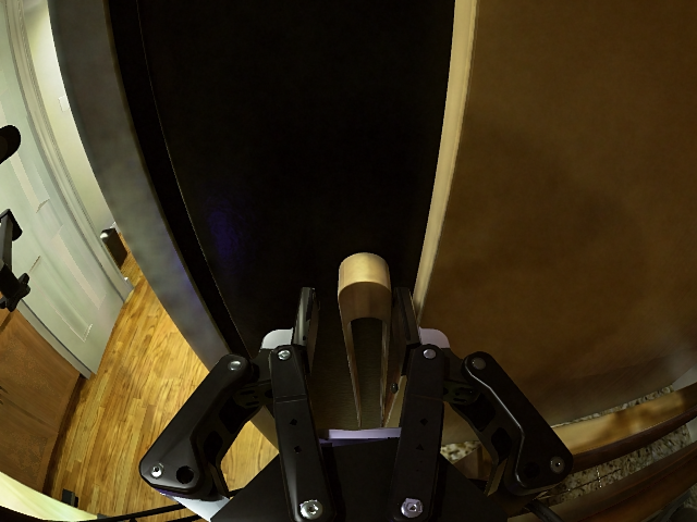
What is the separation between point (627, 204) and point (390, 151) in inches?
4.42

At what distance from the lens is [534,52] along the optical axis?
67 millimetres

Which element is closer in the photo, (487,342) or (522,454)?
(522,454)

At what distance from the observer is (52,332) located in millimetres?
1068

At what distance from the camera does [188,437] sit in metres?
0.078

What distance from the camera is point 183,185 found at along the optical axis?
4.83 inches

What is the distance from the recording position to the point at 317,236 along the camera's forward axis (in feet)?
0.467

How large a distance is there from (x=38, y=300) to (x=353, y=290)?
5.688 ft

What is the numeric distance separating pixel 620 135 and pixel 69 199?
202.8 centimetres

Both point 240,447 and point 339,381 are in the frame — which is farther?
point 240,447

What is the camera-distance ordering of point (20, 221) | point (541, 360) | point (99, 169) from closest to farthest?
point (99, 169) → point (541, 360) → point (20, 221)

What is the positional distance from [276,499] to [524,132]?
5.28 inches

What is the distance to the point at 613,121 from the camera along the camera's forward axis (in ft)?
0.254

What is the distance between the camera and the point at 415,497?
6.3cm

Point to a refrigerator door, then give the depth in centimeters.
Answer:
(72, 37), 7.0 centimeters

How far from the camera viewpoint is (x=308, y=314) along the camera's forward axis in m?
0.130

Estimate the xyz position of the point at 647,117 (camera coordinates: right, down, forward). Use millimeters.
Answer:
(116, -55, 73)

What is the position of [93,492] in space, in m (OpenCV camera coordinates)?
(-1.256, 1.138, 0.873)
